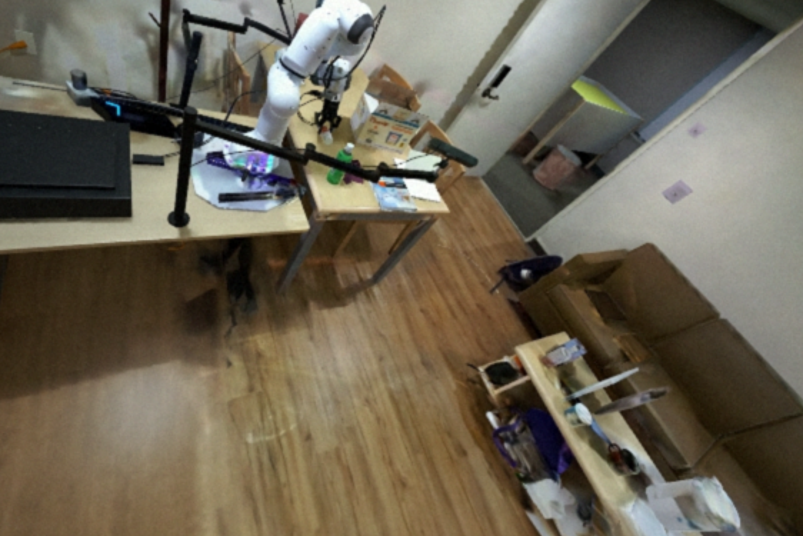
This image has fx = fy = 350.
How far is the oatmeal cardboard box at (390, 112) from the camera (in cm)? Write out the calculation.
True size ≈ 35.4 cm
Edge pixels: (378, 148), (400, 86)
Apparent size = √((400 - 378)² + (148 - 86)²) = 66 px
Depth = focal length × true size / apparent size = 350 × 35.4 / 66 = 187.7 cm
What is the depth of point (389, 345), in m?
2.089
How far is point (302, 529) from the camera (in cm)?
138.6
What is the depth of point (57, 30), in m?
1.801
